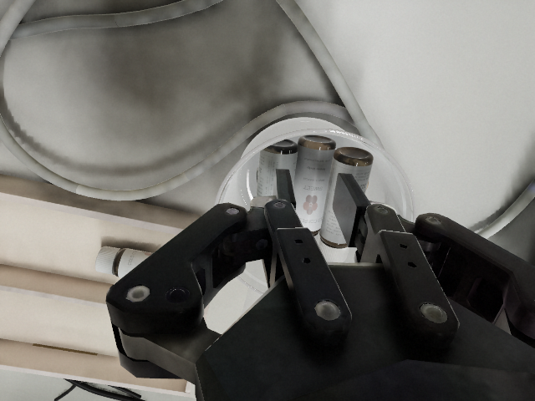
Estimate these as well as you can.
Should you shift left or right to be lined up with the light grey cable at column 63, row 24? Left
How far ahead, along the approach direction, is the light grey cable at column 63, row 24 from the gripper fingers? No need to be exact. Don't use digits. Seven centimetres
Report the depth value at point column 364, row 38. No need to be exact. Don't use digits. Twenty-one centimetres
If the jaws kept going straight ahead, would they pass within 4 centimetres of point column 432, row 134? No
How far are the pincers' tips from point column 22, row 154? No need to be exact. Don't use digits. Twenty centimetres
